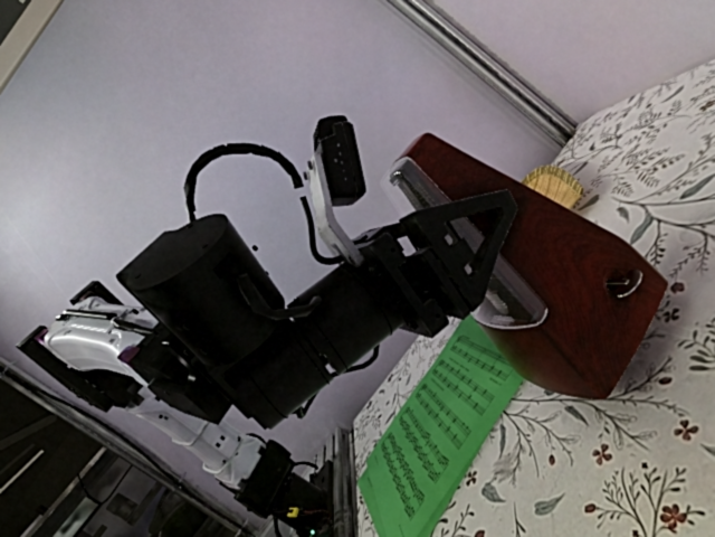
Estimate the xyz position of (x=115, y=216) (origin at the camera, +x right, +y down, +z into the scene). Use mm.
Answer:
(-467, -100, 765)

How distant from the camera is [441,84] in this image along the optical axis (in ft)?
2.513

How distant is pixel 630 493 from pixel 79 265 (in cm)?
89.5

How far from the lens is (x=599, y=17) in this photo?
547 mm

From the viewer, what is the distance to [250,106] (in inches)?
29.73

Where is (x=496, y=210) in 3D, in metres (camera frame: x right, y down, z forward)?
(0.091, -0.038, 0.258)

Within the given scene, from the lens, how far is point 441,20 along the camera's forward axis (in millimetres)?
735

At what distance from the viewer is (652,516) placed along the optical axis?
0.220 meters

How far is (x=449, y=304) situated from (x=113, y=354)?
25.7 centimetres

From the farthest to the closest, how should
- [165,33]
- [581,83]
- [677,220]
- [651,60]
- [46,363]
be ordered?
[165,33] → [581,83] → [651,60] → [46,363] → [677,220]

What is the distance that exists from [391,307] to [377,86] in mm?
640

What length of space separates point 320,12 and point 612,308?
0.741m

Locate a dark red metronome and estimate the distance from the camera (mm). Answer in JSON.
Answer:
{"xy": [572, 351], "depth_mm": 252}

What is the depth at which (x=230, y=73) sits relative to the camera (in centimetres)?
74.9

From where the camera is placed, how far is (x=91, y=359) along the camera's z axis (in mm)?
369

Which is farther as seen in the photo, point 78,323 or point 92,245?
point 92,245

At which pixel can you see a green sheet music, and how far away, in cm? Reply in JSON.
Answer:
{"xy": [469, 375], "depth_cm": 48.1}

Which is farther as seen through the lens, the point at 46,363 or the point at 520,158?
the point at 520,158

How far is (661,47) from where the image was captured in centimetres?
52.6
